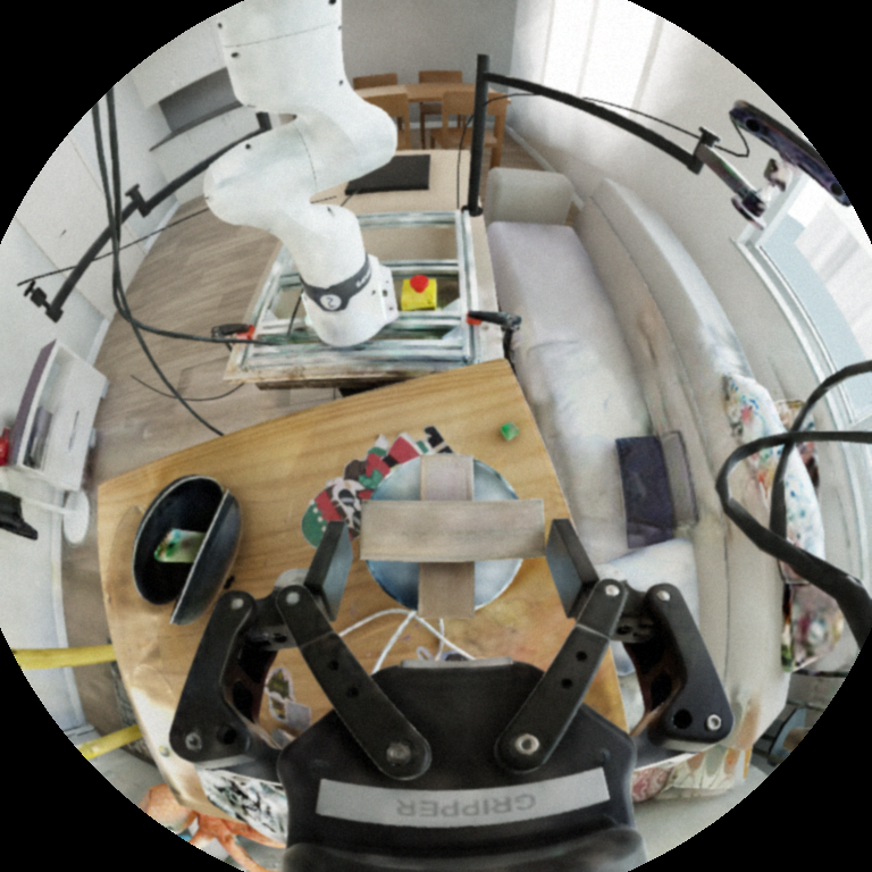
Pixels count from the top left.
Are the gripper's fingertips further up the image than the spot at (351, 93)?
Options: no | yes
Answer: no
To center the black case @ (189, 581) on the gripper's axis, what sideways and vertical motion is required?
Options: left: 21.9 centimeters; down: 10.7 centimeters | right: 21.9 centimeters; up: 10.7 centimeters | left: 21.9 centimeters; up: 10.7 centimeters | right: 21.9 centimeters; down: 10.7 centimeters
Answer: left: 21.9 centimeters; down: 10.7 centimeters
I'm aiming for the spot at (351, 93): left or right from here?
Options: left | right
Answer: left
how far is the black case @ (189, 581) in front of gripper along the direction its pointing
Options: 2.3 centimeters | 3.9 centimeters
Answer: 2.3 centimeters
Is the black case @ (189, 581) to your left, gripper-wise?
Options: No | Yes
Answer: Yes
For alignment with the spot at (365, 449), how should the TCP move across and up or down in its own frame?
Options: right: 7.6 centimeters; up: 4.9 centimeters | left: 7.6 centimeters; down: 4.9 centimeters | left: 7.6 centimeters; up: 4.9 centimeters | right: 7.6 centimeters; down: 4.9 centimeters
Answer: left: 7.6 centimeters; down: 4.9 centimeters
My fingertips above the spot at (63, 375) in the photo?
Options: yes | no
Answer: no
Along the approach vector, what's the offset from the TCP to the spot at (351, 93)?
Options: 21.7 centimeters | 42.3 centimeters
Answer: 21.7 centimeters
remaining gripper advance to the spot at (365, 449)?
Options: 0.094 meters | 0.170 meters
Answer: 0.170 meters
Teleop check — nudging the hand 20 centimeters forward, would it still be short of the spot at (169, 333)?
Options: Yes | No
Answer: No
